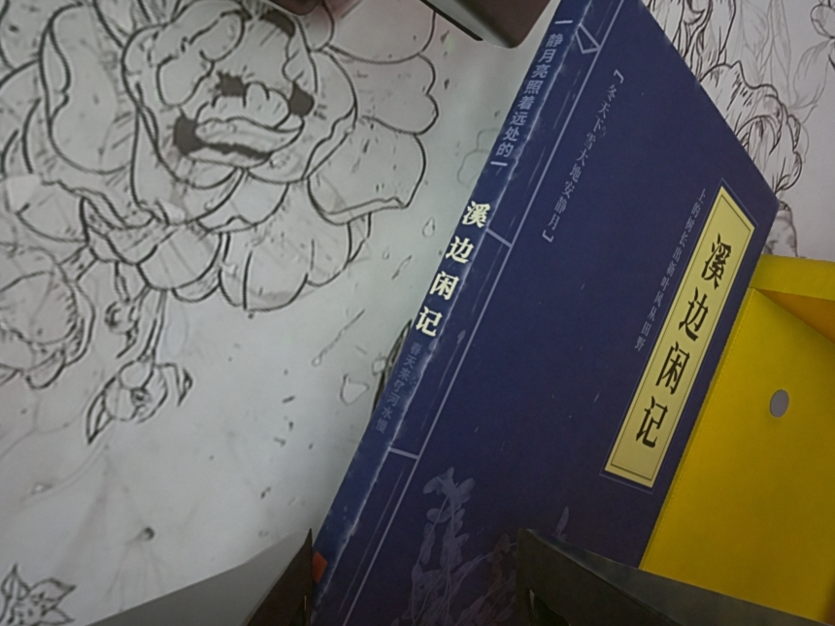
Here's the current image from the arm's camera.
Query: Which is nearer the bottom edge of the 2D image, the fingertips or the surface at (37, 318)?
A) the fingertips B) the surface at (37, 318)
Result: A
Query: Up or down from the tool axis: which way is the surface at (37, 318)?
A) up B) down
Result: A
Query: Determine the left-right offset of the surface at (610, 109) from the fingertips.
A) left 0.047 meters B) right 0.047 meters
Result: B
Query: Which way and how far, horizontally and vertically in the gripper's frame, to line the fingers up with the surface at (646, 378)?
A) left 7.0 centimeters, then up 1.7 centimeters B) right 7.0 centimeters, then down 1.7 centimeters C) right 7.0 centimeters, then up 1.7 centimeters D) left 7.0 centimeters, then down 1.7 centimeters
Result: C
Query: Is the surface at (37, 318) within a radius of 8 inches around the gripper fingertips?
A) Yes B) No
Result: A
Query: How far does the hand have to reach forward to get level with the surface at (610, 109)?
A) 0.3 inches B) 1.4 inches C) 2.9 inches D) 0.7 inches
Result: B
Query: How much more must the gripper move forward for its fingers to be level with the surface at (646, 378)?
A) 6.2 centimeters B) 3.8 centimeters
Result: A
